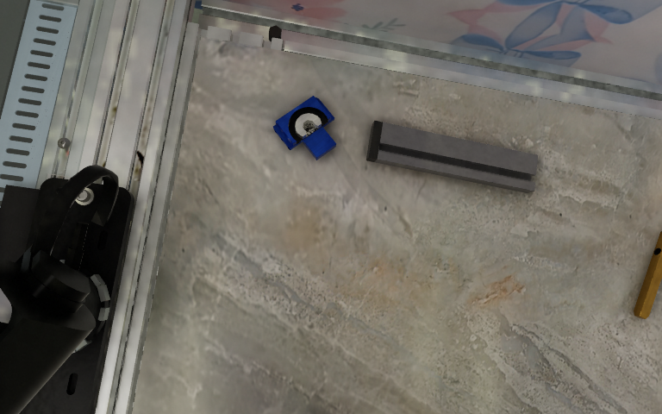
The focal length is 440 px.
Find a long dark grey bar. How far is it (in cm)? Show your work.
Pixel: (518, 176)
Opposite edges: (368, 140), (536, 174)
Size in pixels = sqrt((536 - 368)^2 + (174 - 140)^2) = 171 px
Actual size: about 16.0 cm
Distance from the camera = focal length * actual size / size in pixels = 440 * 16.0 / 171 = 41.2 cm
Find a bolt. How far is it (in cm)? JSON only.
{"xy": [654, 282], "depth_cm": 41.1}
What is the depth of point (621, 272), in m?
0.418
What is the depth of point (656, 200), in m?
0.434
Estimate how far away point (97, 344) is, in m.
0.341
